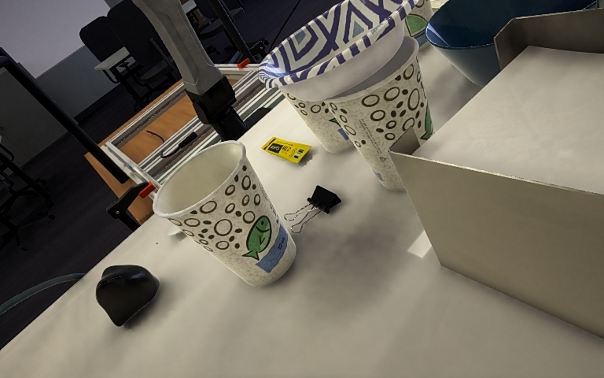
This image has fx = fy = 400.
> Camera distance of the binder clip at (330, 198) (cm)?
39.2 centimeters
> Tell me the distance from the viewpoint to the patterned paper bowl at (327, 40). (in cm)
38.2 centimeters
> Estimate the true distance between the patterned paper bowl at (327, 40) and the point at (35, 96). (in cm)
91.4 centimeters
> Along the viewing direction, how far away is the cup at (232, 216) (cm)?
30.7 centimeters
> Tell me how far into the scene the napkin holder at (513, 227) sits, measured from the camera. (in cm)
19.5 centimeters
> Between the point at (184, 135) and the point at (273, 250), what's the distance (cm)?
81.3 centimeters
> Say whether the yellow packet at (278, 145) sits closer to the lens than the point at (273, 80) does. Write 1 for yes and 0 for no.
0
